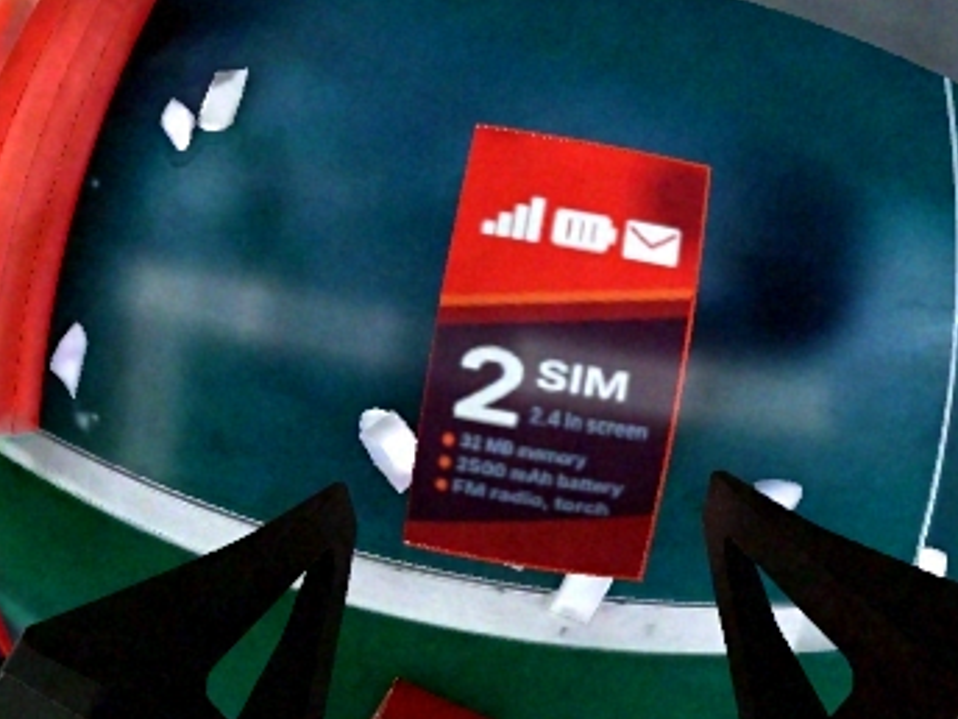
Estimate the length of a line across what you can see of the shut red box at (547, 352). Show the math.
True span ~ 8.0 cm
Endpoints: (434, 334), (684, 375)
Span in the image = sqrt((684 - 434)**2 + (375 - 334)**2) = 253 px
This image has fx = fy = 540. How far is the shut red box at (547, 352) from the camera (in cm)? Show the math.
Distance = focal length * true span / span in the image = 540 * 8.0 / 253 = 17.1 cm
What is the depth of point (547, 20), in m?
0.341
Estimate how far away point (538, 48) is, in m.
0.339
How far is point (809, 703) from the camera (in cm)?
7.0
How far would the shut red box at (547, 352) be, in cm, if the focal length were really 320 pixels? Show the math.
Distance = focal length * true span / span in the image = 320 * 8.0 / 253 = 10.1 cm
